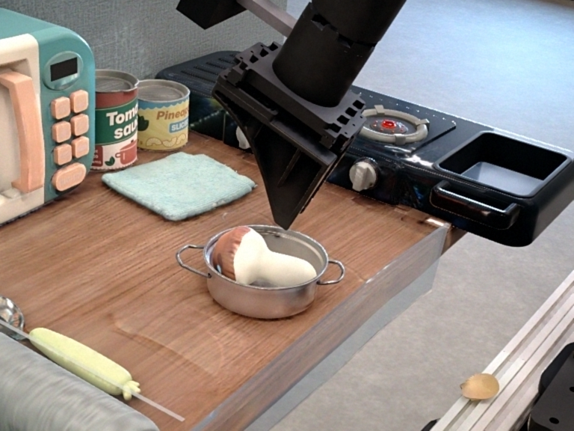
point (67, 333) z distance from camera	63.8 centimeters.
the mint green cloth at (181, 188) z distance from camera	83.9 centimeters.
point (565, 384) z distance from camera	59.2 centimeters.
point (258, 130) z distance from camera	64.3 centimeters.
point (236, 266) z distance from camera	68.1 centimeters.
